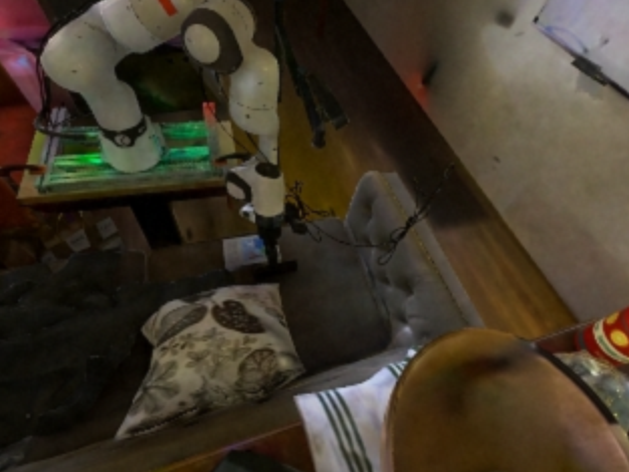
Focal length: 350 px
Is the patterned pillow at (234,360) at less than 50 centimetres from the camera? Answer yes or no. no
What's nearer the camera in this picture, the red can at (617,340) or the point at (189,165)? the red can at (617,340)
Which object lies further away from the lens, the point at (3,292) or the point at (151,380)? the point at (3,292)
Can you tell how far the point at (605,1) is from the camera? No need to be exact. approx. 141 centimetres
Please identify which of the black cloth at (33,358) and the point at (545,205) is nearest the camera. the black cloth at (33,358)
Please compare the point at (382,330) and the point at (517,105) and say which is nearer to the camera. the point at (382,330)
